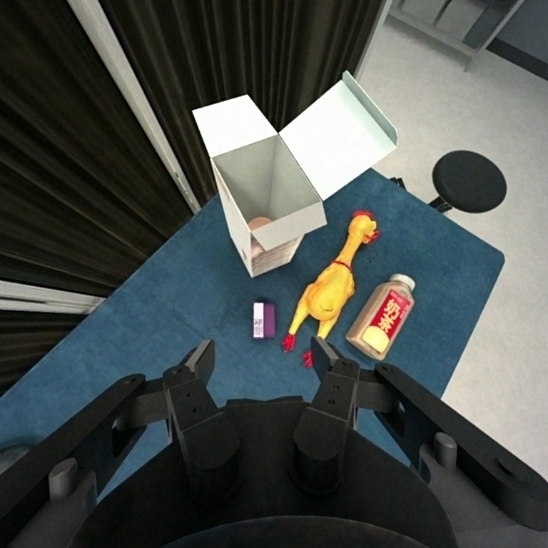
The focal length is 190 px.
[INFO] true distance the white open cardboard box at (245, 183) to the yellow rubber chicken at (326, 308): 234 mm
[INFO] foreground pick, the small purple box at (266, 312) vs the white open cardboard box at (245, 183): The white open cardboard box
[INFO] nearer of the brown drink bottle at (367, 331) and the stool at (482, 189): The brown drink bottle
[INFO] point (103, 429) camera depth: 66 mm
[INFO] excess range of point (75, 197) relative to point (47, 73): 107 mm
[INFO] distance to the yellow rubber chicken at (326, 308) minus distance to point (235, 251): -76 mm
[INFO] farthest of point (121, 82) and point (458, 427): Point (121, 82)
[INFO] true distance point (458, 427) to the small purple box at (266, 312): 291 mm
